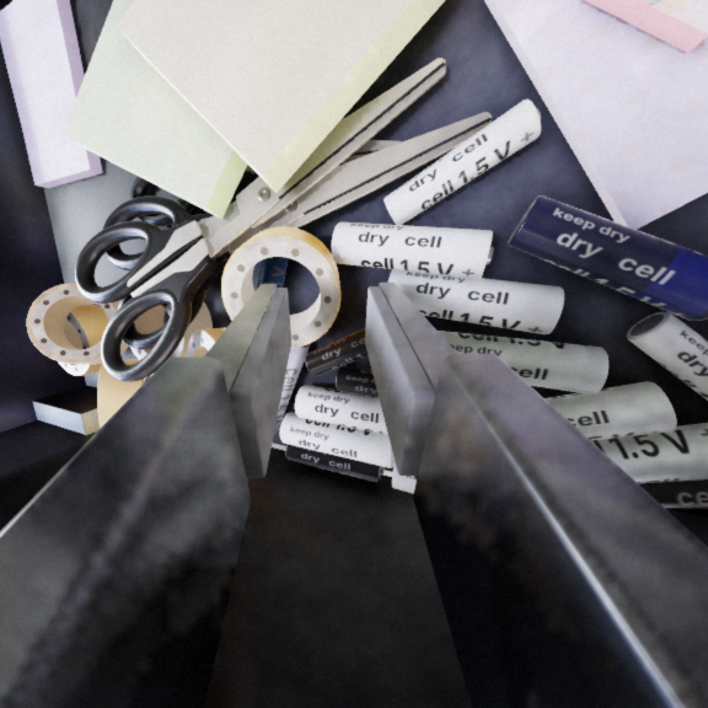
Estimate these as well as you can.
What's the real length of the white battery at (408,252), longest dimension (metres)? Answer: 0.05 m
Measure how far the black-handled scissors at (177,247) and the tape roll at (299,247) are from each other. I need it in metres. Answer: 0.05 m
